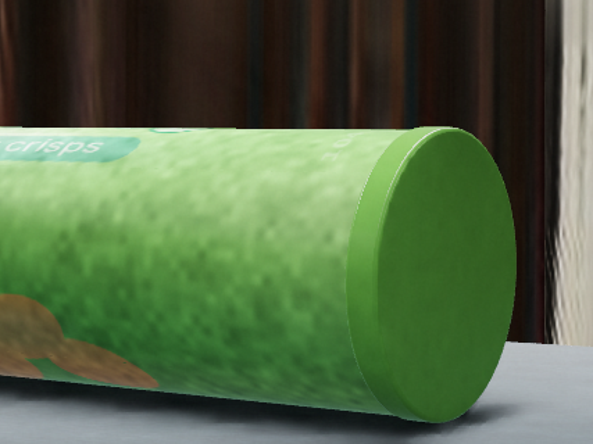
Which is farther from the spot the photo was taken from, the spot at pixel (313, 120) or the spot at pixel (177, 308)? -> The spot at pixel (313, 120).
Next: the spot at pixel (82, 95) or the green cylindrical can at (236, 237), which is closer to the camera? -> The green cylindrical can at (236, 237).
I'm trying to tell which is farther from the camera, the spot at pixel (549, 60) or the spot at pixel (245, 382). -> The spot at pixel (549, 60).
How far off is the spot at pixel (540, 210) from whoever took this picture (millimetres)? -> 1121 millimetres.
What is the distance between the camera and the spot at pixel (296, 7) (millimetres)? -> 1058 millimetres.
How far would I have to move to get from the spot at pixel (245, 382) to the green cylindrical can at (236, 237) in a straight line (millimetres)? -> 36 millimetres.
